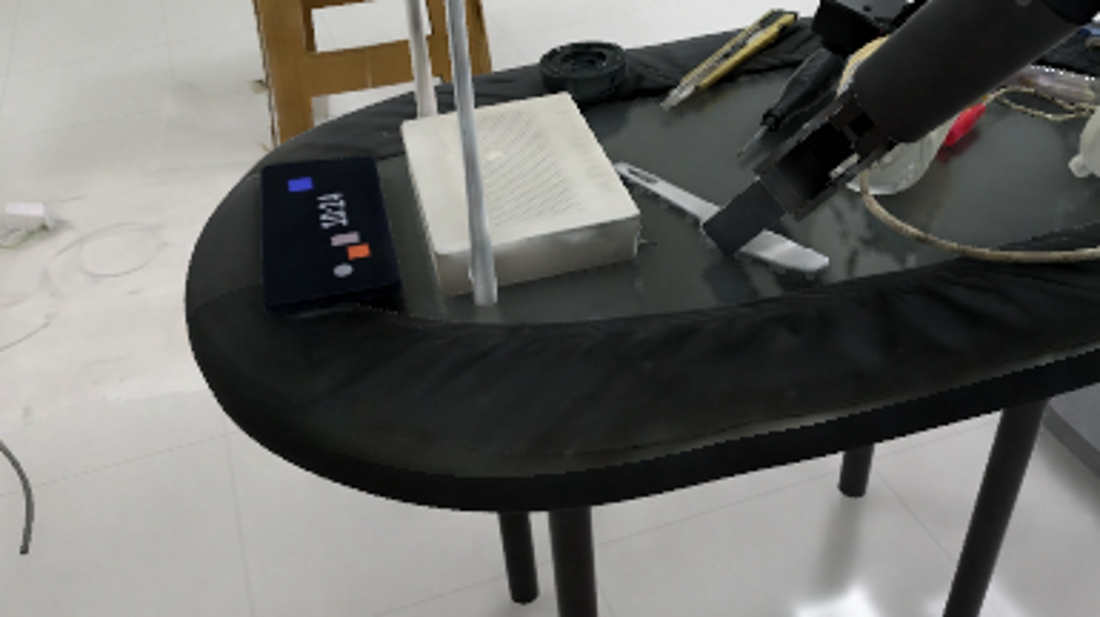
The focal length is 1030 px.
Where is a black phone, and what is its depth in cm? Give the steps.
Position in the image: (330, 241)
Endpoints: (263, 242), (388, 220)
Apparent size = √((388 - 263)² + (242 - 220)²) = 127 px
True size ≈ 6.7 cm
Distance from the camera = focal length · true size / apparent size = 1030 · 6.7 / 127 = 54.3 cm
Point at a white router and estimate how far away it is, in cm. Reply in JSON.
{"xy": [532, 152], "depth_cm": 56.6}
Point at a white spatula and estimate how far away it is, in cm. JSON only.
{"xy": [790, 255], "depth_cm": 52.2}
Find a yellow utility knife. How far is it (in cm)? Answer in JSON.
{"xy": [752, 41], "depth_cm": 70.1}
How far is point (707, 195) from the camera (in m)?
0.578
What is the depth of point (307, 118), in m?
1.513
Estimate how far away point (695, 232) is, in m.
0.550
